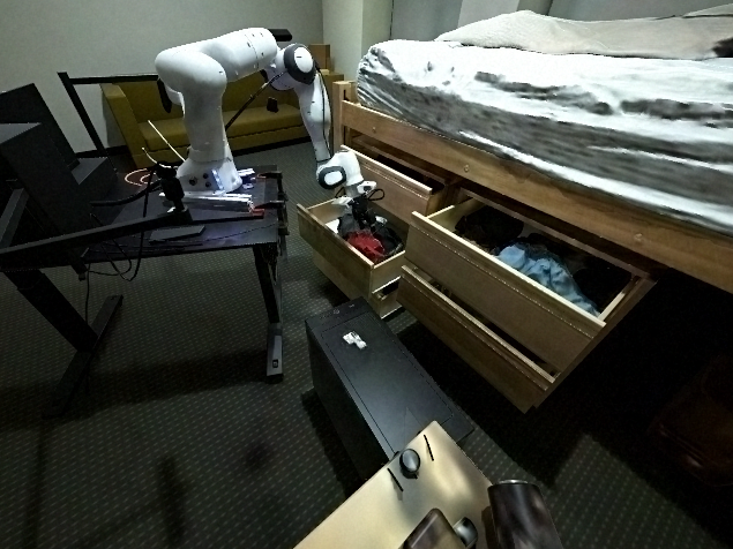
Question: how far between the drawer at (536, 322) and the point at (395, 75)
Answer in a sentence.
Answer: The straight-line distance between the drawer at (536, 322) and the point at (395, 75) is 38.7 in.

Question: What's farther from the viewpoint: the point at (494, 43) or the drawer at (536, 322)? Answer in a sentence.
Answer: Between the point at (494, 43) and the drawer at (536, 322), the object deeper in the scene is the point at (494, 43).

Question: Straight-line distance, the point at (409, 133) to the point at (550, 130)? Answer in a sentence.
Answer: The point at (409, 133) and the point at (550, 130) sit about 20.5 in from each other.

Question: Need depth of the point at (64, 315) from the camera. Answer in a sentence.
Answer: The depth of the point at (64, 315) is 46.5 in.

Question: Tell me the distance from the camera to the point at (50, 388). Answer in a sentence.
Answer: Seen from the camera, the point at (50, 388) lies at a depth of 49.5 in.

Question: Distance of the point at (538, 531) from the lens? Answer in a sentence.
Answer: From where the picture was taken, the point at (538, 531) is about 13.8 in away.

